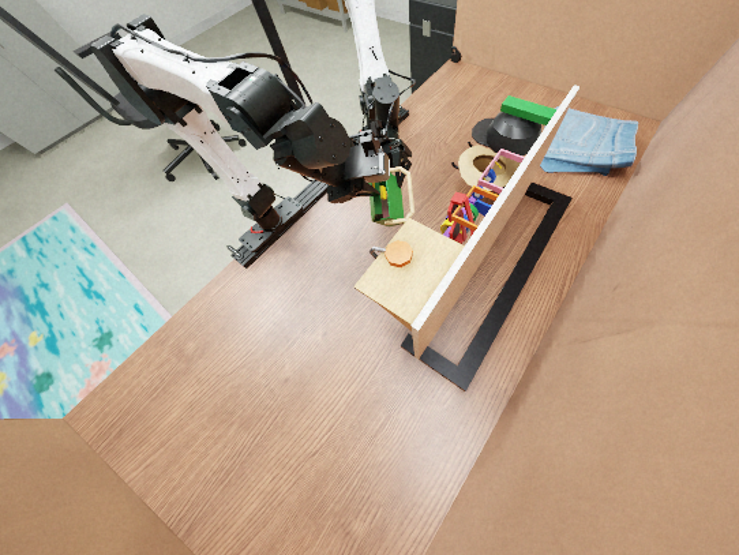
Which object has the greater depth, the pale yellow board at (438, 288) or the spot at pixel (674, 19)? The spot at pixel (674, 19)
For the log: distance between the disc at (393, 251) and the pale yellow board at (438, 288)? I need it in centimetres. 9.5 cm
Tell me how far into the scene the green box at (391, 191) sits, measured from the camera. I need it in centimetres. 60.5 cm
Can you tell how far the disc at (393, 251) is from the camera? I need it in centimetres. 42.1 cm
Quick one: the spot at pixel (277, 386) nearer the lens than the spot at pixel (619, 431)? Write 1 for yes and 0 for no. 0
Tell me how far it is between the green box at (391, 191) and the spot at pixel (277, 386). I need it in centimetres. 52.5 cm
